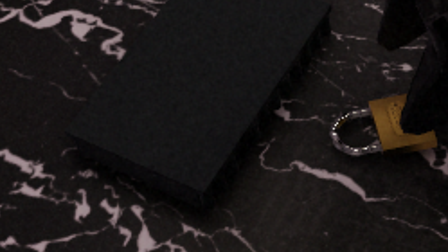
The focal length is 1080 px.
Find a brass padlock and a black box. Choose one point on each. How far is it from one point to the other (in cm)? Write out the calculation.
Brass padlock: pixel (391, 139), depth: about 62.8 cm
Black box: pixel (249, 45), depth: about 69.0 cm
Difference in the image plane: about 8.8 cm
Depth difference = 69.0 - 62.8 = 6.2 cm
Distance = sqrt(difference in the image plane^2 + depth difference^2) = sqrt(8.8^2 + 6.2^2) = 10.8 cm
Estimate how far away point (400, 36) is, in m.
0.632
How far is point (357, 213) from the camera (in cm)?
61.3
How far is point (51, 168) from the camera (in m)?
0.692
